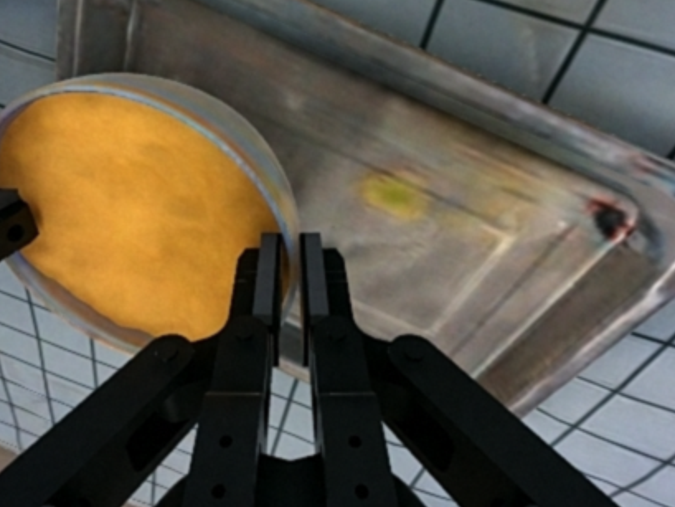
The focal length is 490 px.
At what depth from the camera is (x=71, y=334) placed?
0.327 m

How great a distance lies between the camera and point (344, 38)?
0.505 feet

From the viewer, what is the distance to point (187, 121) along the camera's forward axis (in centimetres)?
12.8

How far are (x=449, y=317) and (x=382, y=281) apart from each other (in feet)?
0.120

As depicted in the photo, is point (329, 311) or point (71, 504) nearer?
point (71, 504)

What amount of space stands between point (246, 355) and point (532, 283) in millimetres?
148

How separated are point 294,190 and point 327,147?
0.027 m

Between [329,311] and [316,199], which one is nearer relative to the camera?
[329,311]

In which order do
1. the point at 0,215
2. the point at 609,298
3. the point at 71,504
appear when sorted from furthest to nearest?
1. the point at 609,298
2. the point at 0,215
3. the point at 71,504

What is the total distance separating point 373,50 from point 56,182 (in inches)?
4.64

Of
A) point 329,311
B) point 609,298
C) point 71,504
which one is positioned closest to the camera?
point 71,504

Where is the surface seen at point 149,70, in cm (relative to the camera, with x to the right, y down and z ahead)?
(-7.9, -7.7, 19.0)

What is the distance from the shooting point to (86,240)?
7.12 inches

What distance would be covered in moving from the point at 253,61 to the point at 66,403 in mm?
337

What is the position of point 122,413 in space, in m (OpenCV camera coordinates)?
(-0.046, 0.034, 0.104)

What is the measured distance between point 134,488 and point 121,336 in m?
0.099

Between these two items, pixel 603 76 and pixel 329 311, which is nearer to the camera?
pixel 329 311

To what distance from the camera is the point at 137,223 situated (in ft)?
0.560

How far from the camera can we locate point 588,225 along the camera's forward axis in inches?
7.84

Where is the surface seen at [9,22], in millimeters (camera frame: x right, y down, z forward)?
(-145, -102, 192)

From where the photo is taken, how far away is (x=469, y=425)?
0.359ft

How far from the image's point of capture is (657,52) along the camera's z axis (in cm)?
16.0

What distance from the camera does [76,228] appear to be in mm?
177
